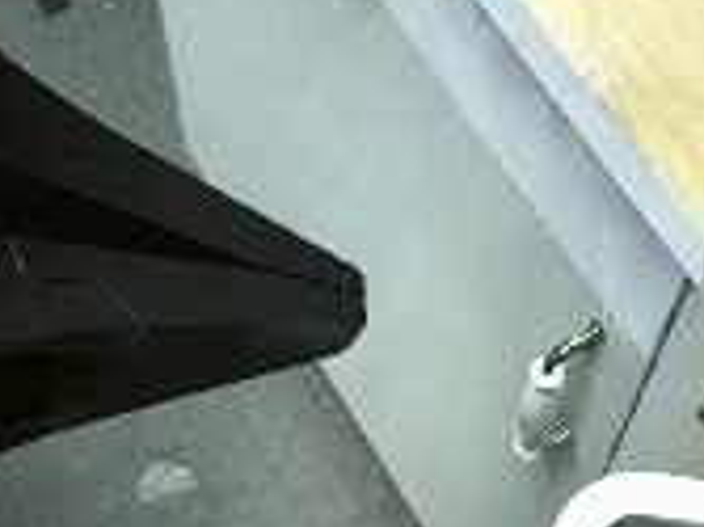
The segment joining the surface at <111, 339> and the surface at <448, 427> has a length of 34.3 inches.
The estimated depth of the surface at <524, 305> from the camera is 31.1 inches.
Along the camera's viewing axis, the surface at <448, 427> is 41.1 inches out.
